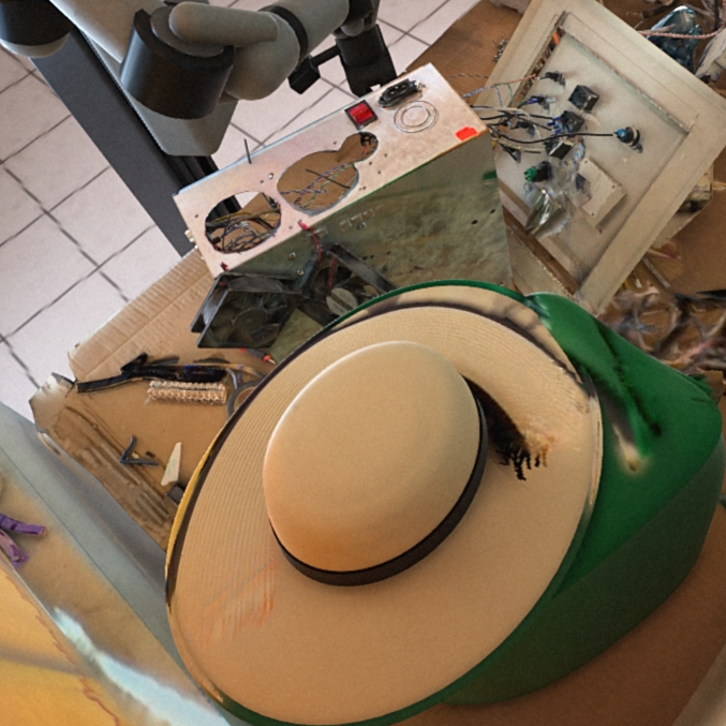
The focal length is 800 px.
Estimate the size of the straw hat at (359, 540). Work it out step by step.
Actual size ~ 35.1 cm
Opposite edges: (206, 693), (557, 343)
Size in the image = sqrt((557 - 206)**2 + (693 - 343)**2) = 496 px
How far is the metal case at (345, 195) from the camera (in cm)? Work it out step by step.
Actual size ~ 31.9 cm
Opposite edges: (184, 221), (496, 172)
Size in the image = sqrt((496 - 184)**2 + (221 - 172)**2) = 316 px
Depth = focal length * actual size / size in the image = 800 * 31.9 / 316 = 80.8 cm
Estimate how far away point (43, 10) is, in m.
0.83
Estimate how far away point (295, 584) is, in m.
0.55
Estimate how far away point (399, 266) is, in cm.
87.8
